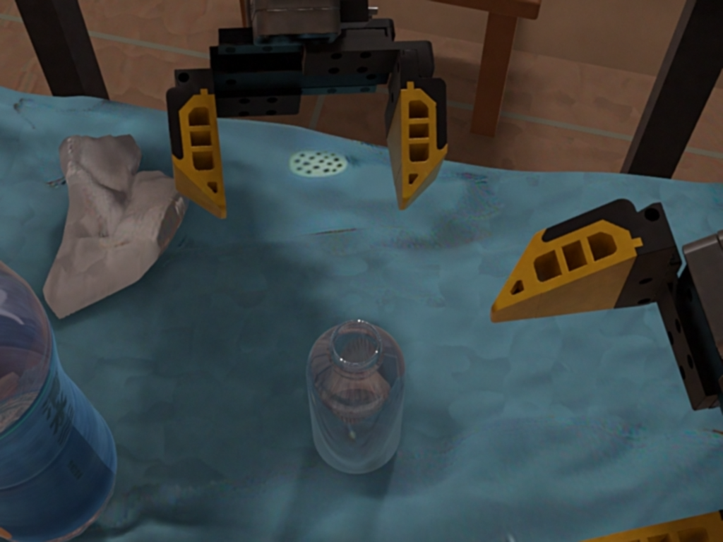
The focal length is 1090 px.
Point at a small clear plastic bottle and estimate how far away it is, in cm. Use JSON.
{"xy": [347, 414], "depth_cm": 55.4}
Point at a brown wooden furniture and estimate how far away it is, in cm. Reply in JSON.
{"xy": [500, 52], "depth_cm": 116.3}
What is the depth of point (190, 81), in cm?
57.9
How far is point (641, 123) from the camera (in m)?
1.056
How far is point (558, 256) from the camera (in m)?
0.438
